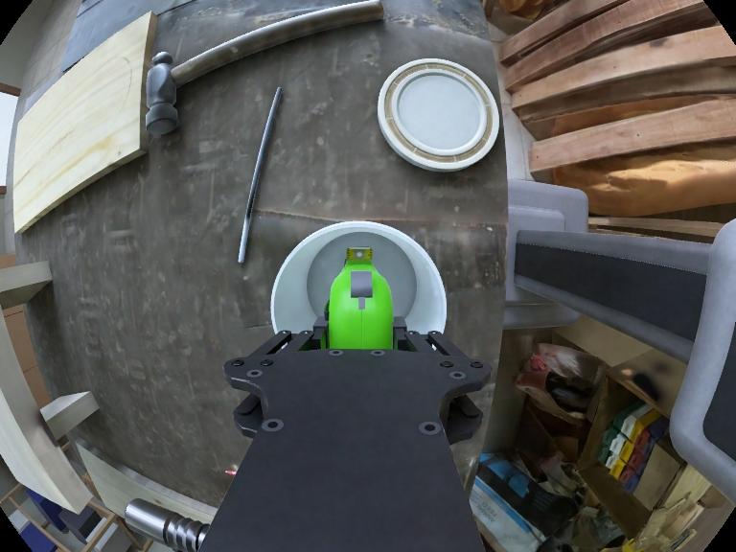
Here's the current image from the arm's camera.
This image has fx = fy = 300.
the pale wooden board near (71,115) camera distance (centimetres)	21.6
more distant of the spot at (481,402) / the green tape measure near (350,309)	spot at (481,402)
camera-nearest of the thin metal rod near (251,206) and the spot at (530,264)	thin metal rod near (251,206)
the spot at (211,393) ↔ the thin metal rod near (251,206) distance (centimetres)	21.0
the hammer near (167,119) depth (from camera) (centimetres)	21.5
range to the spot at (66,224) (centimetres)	25.6
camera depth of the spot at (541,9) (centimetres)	84.8
